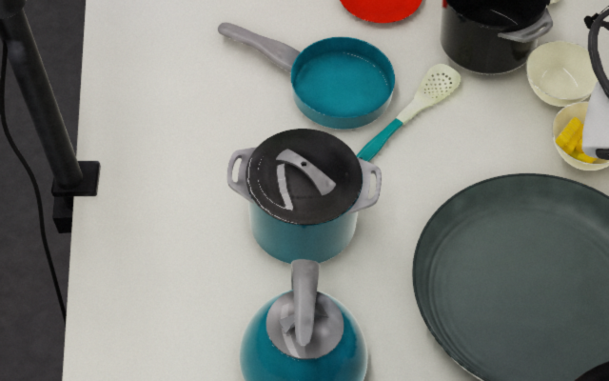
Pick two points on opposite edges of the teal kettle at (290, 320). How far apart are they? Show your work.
Physical size ≈ 10.0 cm
Edge pixels: (249, 320), (356, 320)
Size in pixels = 356 - 249 = 107 px
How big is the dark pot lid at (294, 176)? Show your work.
Physical size ≈ 11.3 cm
Edge pixels: (245, 176), (362, 176)
Size in pixels = 362 - 245 = 117 px
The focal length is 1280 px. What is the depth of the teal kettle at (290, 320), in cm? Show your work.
Depth = focal length * physical size / size in pixels = 1280 * 10.0 / 107 = 119.6 cm
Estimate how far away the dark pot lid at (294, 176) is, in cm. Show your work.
Depth = focal length * physical size / size in pixels = 1280 * 11.3 / 117 = 123.6 cm
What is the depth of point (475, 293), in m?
1.26
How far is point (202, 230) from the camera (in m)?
1.30
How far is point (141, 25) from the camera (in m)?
1.46
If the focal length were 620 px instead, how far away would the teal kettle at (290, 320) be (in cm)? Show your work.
Depth = focal length * physical size / size in pixels = 620 * 10.0 / 107 = 57.9 cm
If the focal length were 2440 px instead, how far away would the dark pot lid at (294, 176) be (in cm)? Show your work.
Depth = focal length * physical size / size in pixels = 2440 * 11.3 / 117 = 235.7 cm
